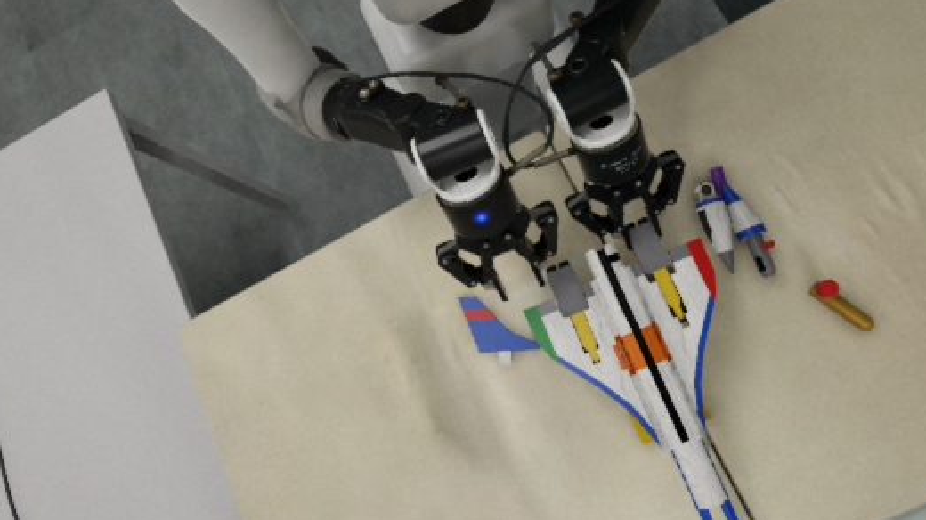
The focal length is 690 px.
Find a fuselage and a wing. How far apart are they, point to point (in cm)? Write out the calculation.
Fuselage: pixel (624, 298), depth ~ 80.0 cm
Wing: pixel (693, 268), depth ~ 79.8 cm
Offset in the image plane ~ 8.7 cm
Depth offset = 80.0 - 79.8 = 0.2 cm
Total distance = sqrt(offset in the image plane**2 + depth offset**2) = sqrt(8.7**2 + 0.2**2) = 8.7 cm
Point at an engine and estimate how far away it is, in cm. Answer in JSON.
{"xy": [656, 253], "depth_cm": 81.4}
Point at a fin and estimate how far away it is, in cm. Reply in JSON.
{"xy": [488, 325], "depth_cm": 93.0}
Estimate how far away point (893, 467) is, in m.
0.810
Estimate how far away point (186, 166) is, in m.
1.564
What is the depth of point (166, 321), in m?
1.181
